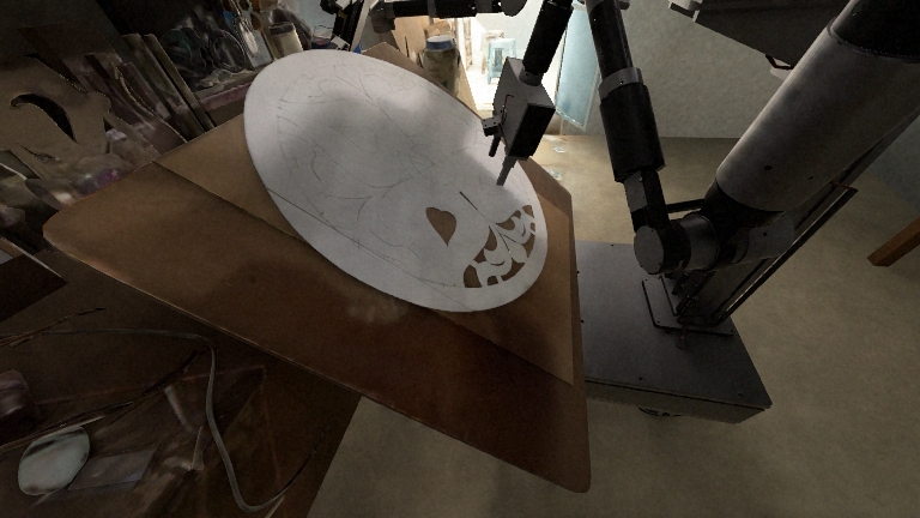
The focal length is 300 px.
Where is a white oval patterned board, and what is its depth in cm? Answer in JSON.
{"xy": [371, 168], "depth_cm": 49.6}
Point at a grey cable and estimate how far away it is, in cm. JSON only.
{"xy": [238, 497], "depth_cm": 26.7}
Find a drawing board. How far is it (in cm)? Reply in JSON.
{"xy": [522, 408], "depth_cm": 42.9}
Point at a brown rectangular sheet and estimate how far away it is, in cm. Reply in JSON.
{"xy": [531, 330], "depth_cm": 51.4}
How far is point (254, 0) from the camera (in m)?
0.71
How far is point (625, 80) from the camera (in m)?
0.34
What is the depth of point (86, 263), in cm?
25.9
